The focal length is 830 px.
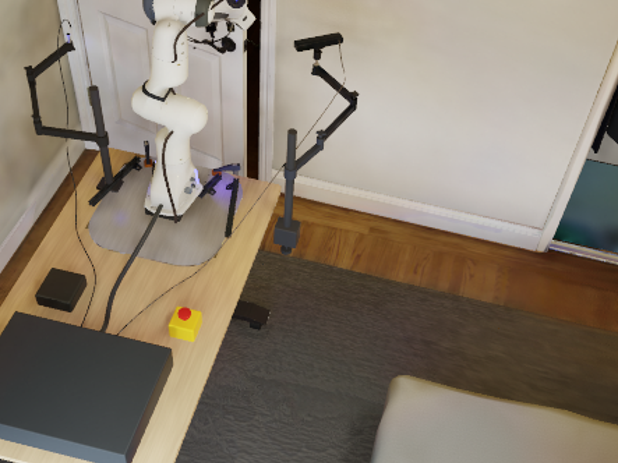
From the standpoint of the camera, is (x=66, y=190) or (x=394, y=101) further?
(x=66, y=190)

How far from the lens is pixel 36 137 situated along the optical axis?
368.1cm

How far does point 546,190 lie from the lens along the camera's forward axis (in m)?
3.631

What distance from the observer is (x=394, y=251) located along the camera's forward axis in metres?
3.840

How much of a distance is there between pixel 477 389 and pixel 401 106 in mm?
1218

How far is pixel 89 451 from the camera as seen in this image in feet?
7.217

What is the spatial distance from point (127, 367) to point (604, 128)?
7.319ft

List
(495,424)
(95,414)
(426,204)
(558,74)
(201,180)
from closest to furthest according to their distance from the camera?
1. (95,414)
2. (495,424)
3. (201,180)
4. (558,74)
5. (426,204)

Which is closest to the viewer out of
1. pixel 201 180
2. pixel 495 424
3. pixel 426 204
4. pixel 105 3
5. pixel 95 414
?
pixel 95 414

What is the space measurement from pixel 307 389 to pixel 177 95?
4.310ft

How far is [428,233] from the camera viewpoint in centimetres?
392.9

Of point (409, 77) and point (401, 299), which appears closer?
point (409, 77)

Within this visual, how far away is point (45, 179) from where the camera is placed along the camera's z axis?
384.8 cm

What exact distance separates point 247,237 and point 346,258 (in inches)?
41.23

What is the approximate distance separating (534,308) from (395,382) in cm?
116.6

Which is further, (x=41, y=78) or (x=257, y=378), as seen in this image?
(x=41, y=78)

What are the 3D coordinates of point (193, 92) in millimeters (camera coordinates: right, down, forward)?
(-497, -596, 3603)

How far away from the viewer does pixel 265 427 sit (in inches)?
125.62

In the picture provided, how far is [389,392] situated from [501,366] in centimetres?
87.7

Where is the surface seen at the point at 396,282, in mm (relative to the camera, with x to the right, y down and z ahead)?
(393, 228, 3709)

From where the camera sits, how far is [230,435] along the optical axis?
10.367 feet

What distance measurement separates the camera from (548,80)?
3.232 meters

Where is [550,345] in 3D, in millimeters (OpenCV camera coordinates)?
(1032, 486, 3520)
